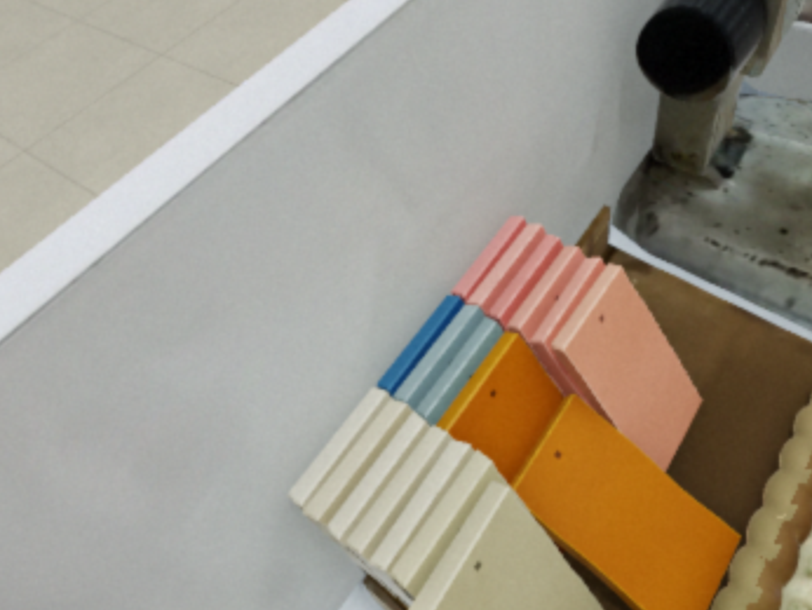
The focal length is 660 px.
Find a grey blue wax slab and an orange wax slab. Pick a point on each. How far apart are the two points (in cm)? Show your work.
Grey blue wax slab: pixel (475, 346), depth ≈ 26.2 cm
Orange wax slab: pixel (583, 472), depth ≈ 26.4 cm
Gap in the image plane ≈ 6.7 cm
Depth gap = 26.4 − 26.2 = 0.2 cm
Total distance = √(gap in the image plane² + depth gap²) = √(6.7² + 0.2²) = 6.7 cm
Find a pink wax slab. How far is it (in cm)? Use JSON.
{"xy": [529, 270], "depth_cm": 28.2}
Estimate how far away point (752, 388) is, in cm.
32.0
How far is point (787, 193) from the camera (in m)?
0.406
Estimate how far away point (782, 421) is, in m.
0.308
